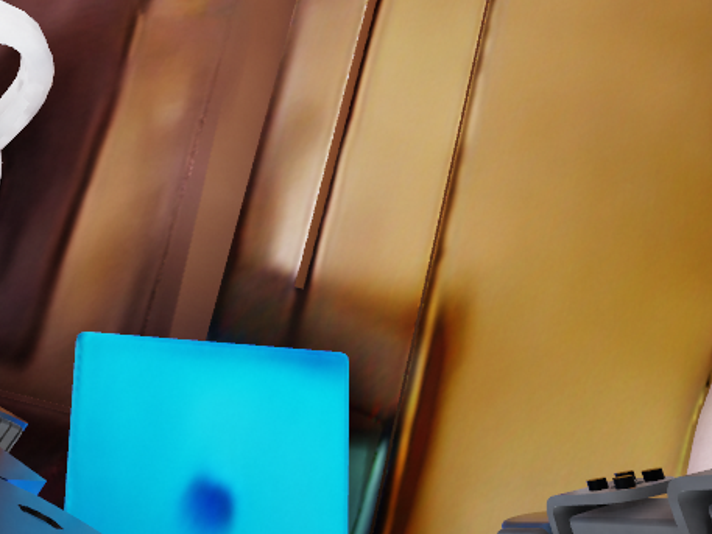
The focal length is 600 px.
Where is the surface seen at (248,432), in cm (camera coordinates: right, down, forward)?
(-3.4, 5.1, 18.2)

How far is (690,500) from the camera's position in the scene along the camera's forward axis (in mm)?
96

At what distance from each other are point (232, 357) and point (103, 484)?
0.176 feet

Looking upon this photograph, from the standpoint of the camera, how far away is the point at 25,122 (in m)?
0.23

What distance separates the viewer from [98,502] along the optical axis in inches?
6.81

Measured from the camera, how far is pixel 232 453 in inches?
7.08

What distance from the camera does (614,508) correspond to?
117 mm

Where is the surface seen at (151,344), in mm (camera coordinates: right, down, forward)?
(-64, 25, 183)

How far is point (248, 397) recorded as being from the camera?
0.602 ft

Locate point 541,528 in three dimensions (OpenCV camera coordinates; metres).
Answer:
(0.040, 0.057, 0.131)

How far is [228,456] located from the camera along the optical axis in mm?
180

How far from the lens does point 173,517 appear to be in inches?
6.87

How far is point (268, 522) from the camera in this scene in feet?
0.58
